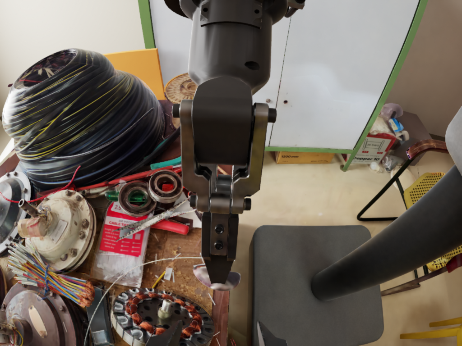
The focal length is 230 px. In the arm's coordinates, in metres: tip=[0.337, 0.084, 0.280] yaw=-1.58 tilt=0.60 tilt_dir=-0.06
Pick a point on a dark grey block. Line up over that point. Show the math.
Dark grey block: at (103, 323)
Going straight down, the gripper lands at: (221, 321)
Gap right in the image ≈ -0.177 m
Gap up in the image ≈ -0.028 m
Image right, in the arm's axes = (cos(yaw), sin(yaw)) = (cos(-1.58), sin(-1.58)) = (-0.009, -1.000)
Image up, in the arm's axes = (-sin(yaw), cos(yaw)) = (1.000, -0.009)
Move = gap right × image right + gap up × image up = -0.177 × (-0.009, -1.000) + (-0.028) × (1.000, -0.009) = (-0.026, 0.177) m
New position = tip + move = (0.337, 0.084) + (-0.026, 0.177) = (0.311, 0.261) m
Distance to move = √((-0.026)² + 0.177²) = 0.179 m
Lined up before the move (within 0.02 m)? 0.179 ≥ 0.02, so no
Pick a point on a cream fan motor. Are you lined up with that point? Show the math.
Cream fan motor: at (67, 225)
Going straight down, the gripper lands at: (221, 321)
Gap right in the image ≈ -0.250 m
Gap up in the image ≈ 0.111 m
Image right, in the arm's axes = (cos(yaw), sin(yaw)) = (cos(-1.58), sin(-1.58)) = (-0.009, -1.000)
Image up, in the arm's axes = (-sin(yaw), cos(yaw)) = (1.000, -0.009)
Move = gap right × image right + gap up × image up = -0.250 × (-0.009, -1.000) + 0.111 × (1.000, -0.009) = (0.113, 0.249) m
New position = tip + move = (0.337, 0.084) + (0.113, 0.249) = (0.450, 0.333) m
Distance to move = √(0.113² + 0.249²) = 0.273 m
Lined up (within 0.02 m)? 0.273 ≥ 0.02, so no
